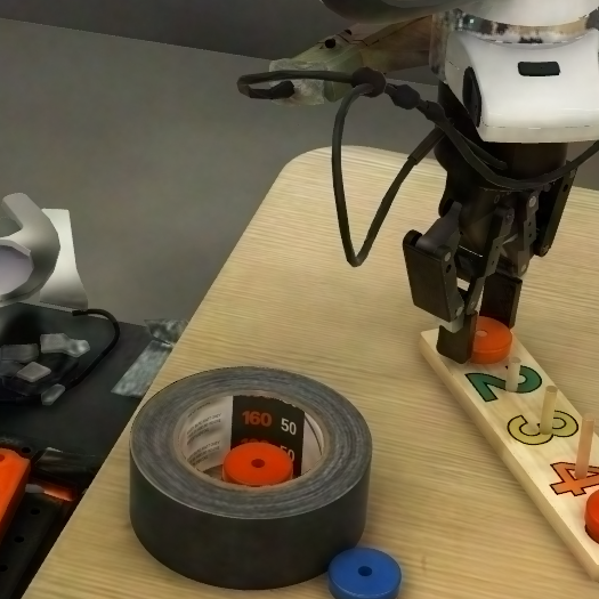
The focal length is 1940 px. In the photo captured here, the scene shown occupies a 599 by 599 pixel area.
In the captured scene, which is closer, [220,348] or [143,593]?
[143,593]

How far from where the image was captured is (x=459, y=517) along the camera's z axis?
41.16 inches

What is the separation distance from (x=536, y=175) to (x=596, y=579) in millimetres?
217

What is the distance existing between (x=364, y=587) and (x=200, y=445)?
0.427 feet

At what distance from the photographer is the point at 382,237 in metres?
1.27

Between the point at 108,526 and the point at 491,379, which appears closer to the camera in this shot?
the point at 108,526

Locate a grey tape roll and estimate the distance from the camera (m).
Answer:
[315, 432], 1.034 m

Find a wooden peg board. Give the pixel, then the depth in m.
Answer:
(543,463), 1.066 m

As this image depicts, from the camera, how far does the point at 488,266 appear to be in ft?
3.56

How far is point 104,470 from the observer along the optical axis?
3.487ft

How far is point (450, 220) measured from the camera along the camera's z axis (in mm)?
1060

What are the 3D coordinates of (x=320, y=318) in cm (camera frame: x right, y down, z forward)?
(1.3, 1.2, 119.1)

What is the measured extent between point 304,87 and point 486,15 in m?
0.11

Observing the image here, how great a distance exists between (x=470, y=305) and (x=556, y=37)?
17.8 cm

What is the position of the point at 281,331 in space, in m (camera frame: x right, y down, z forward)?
(-0.011, 0.019, 1.178)

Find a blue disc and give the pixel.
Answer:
(357, 576)

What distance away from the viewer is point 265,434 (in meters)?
1.06

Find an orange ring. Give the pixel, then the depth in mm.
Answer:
(498, 331), 1146 mm

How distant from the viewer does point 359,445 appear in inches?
39.98

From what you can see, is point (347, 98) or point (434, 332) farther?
point (434, 332)

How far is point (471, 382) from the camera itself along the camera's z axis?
1.12 metres
